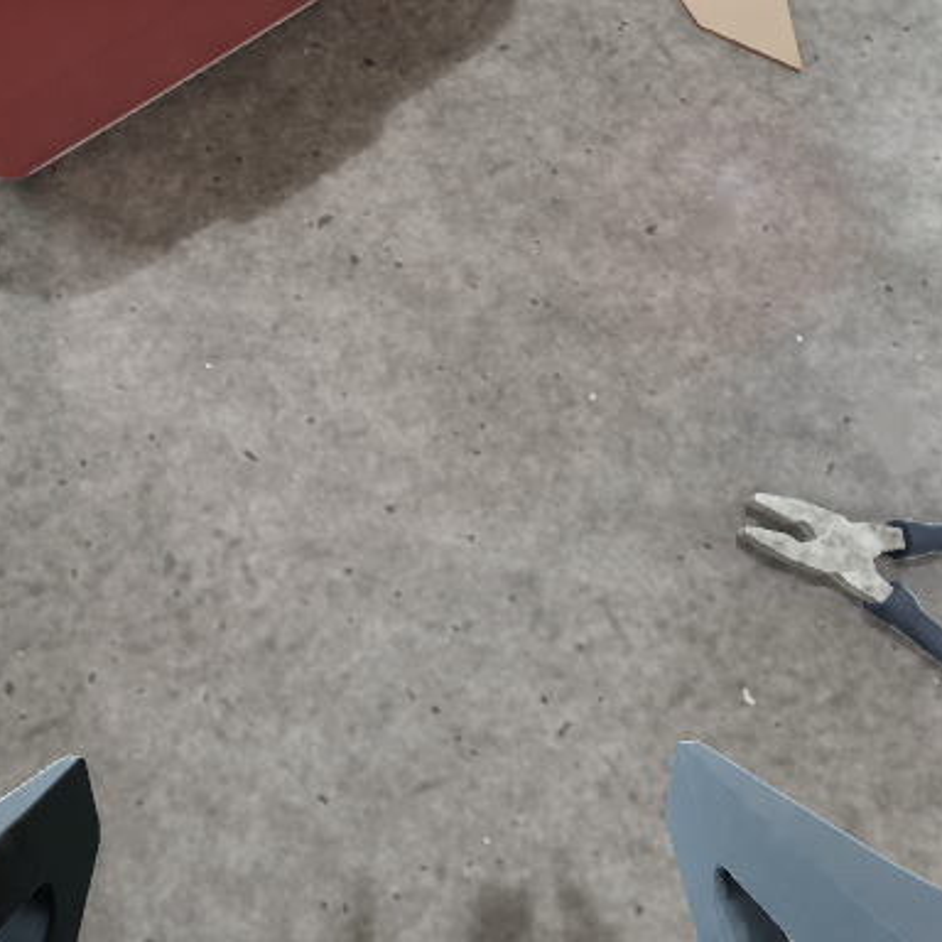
lateral move to align with pixel (219, 11) = left 7.8cm
lateral move to align with pixel (50, 96) = left 15.6cm
pixel (50, 96) z-depth = 38.5cm
pixel (219, 11) distance to camera = 40.4cm
Fingers up or down in cam image for pixel (219, 11) = up
